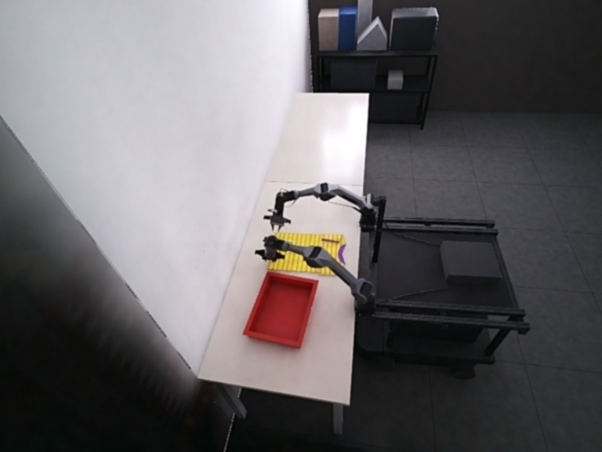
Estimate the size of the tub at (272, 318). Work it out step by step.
Physical span ≈ 28.8 cm
Opposite edges: (255, 301), (309, 315)
Span in the image = sqrt((309 - 255)^2 + (315 - 301)^2) = 56 px
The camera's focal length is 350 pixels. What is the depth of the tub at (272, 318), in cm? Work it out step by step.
Distance = focal length * physical span / span in the image = 350 * 28.8 / 56 = 180.0 cm
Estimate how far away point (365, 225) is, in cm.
215.1
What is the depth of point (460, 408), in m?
2.139
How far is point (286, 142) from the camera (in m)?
2.859
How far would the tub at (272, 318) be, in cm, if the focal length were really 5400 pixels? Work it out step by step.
Distance = focal length * physical span / span in the image = 5400 * 28.8 / 56 = 2777.1 cm
